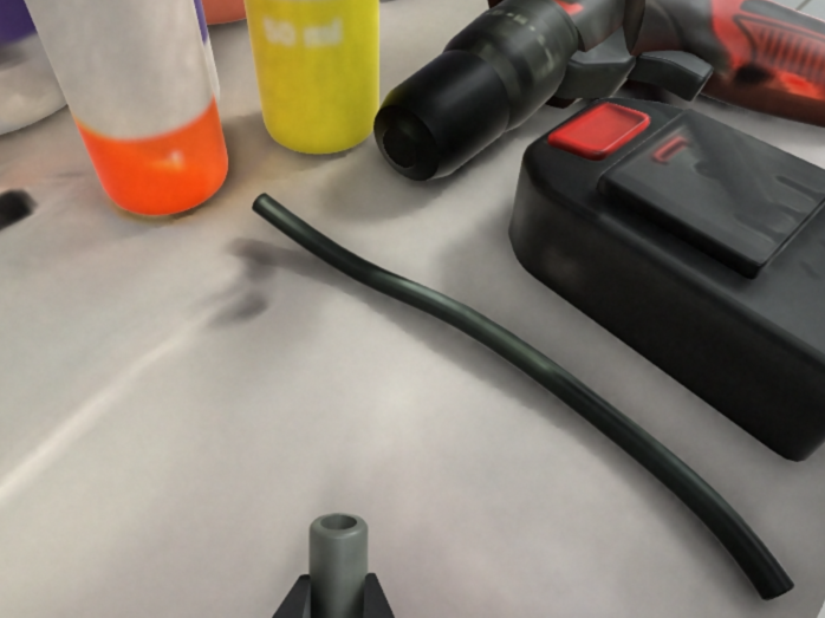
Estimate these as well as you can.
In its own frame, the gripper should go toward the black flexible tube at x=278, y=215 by 0.03 m to the left and 0.05 m up.
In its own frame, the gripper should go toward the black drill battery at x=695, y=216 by 0.09 m to the right and 0.06 m up.
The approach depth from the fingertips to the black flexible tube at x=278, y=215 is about 0.11 m.
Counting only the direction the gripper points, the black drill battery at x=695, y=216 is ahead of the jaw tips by 0.07 m.
